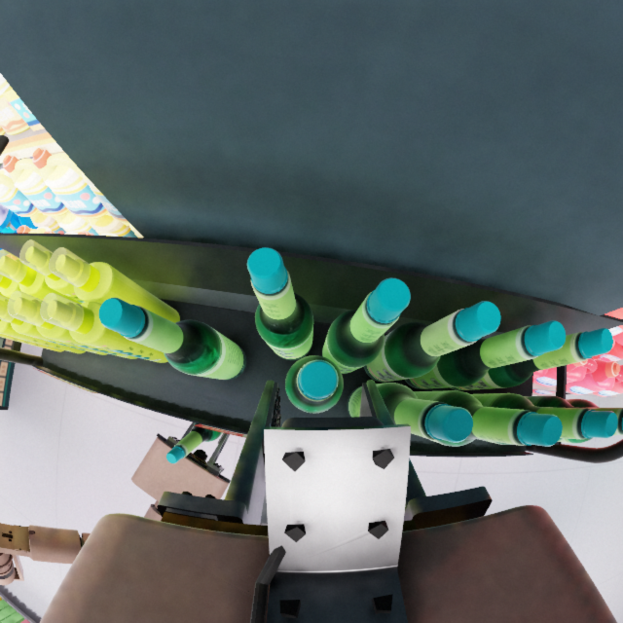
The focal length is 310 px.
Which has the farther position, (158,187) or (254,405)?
(254,405)

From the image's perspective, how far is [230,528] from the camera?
0.229 feet

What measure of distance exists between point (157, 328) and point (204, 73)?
0.139m

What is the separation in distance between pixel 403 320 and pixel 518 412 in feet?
0.616

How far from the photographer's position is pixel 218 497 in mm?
429

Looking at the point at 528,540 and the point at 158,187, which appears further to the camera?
the point at 158,187

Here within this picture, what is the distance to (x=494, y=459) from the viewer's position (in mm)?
1478

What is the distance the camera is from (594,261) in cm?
13.8

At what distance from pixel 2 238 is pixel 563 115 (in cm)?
49.0

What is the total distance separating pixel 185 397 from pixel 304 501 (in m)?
0.356

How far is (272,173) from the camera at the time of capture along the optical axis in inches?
5.81

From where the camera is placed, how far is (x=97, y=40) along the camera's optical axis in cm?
6.5

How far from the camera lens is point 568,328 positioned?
0.841 ft

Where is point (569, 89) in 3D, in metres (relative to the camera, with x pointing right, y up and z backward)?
(0.085, 0.073, -0.057)

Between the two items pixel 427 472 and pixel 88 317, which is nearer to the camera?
pixel 88 317

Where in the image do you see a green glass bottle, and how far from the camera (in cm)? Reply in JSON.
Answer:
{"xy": [418, 346], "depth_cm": 21.3}

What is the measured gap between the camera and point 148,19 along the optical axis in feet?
0.202

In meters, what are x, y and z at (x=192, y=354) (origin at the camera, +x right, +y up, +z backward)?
(-0.092, -0.034, -0.226)
